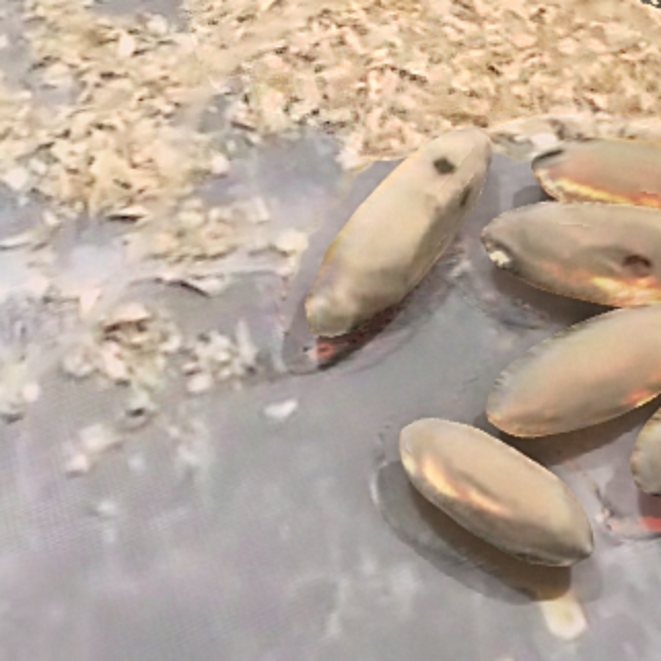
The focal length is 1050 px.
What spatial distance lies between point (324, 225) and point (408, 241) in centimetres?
4.6

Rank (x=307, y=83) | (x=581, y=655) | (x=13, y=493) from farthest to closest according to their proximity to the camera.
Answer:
1. (x=307, y=83)
2. (x=13, y=493)
3. (x=581, y=655)

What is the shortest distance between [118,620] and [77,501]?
1.57 inches

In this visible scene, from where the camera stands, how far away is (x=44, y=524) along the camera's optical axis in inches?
12.43

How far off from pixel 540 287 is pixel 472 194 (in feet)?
0.14

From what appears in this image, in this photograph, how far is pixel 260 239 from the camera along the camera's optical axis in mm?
379

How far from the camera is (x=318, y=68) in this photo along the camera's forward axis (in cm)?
42.3

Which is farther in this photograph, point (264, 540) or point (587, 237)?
point (587, 237)

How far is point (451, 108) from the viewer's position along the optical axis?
16.24 inches

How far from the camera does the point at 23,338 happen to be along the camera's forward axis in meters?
0.35

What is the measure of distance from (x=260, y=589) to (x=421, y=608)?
0.148 ft

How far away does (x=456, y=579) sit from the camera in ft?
1.01

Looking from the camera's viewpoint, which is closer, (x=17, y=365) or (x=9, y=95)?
(x=17, y=365)

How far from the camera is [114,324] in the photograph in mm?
358

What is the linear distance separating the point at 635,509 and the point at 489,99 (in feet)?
0.57

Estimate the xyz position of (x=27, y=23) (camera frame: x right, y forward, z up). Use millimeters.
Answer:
(-135, 452, 137)

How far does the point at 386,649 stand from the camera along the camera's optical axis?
0.969 ft

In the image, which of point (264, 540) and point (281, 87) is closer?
point (264, 540)

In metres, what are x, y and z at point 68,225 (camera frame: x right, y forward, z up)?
(-0.098, 0.383, 0.039)

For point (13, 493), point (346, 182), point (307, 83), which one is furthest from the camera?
point (307, 83)

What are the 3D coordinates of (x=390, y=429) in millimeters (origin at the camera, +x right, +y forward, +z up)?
(18, 334, -30)

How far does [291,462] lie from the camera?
32.8 centimetres

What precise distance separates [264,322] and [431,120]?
113mm
